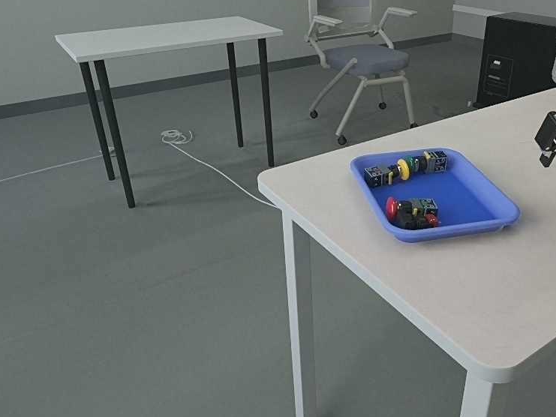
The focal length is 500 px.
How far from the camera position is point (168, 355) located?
1609 mm

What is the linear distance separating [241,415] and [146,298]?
2.074 feet

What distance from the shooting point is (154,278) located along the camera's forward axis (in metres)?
1.947

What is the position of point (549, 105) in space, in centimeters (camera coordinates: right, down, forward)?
(72.2, -27.4, 122.5)

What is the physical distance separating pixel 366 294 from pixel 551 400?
66.4cm

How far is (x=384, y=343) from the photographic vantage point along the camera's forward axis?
1.559 meters

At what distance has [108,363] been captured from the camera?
5.267ft

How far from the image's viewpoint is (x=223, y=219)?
7.477 feet

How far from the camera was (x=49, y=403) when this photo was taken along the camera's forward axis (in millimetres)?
1499

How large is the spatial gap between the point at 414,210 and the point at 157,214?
1769 mm

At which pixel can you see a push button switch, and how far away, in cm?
(437,159), 90.7 cm

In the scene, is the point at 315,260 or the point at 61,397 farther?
the point at 315,260

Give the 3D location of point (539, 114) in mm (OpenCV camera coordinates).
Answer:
(662, -238, 1173)

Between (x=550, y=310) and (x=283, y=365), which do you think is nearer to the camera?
(x=550, y=310)

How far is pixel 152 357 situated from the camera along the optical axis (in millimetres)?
1608

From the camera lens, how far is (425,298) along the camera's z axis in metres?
0.632

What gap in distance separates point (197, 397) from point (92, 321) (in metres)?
0.521
